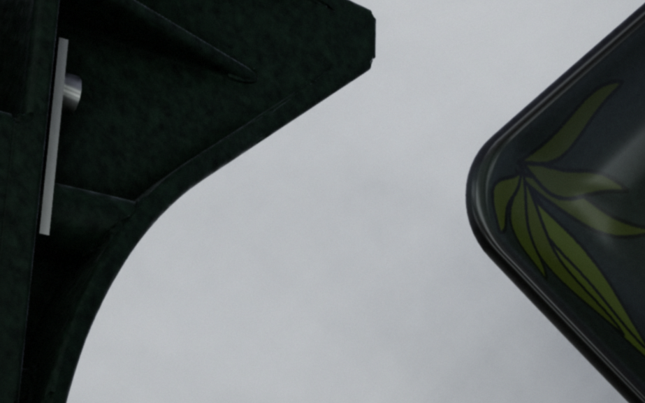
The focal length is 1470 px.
> How far is the surface at column 45, row 24 from me, looking through this camera?
Close to 0.226 m.
> Checking: how far is the surface at column 112, row 390 from my camera right now?
About 0.552 m from the camera.
> Say which is nearer to the lens: the surface at column 570, row 251 or the surface at column 283, row 189.
Going with the surface at column 570, row 251.
